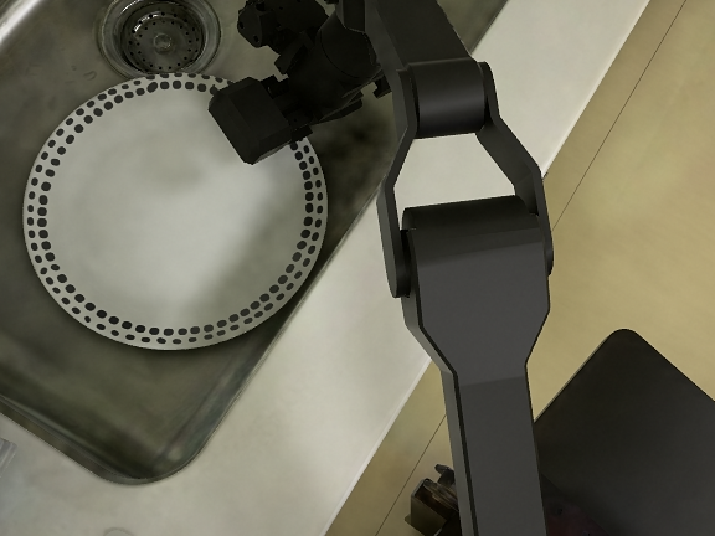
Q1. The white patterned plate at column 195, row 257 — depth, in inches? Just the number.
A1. 31.8

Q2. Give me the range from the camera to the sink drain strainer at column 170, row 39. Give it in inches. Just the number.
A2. 35.4

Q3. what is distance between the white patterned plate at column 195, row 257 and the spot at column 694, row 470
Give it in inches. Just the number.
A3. 17.7

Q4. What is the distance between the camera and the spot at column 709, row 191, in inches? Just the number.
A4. 64.7

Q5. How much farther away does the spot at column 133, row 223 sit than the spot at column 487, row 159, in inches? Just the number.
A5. 4.5

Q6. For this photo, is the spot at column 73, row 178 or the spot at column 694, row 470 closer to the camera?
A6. spot at column 694, row 470

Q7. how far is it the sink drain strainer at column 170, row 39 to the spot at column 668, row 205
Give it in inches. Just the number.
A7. 41.4

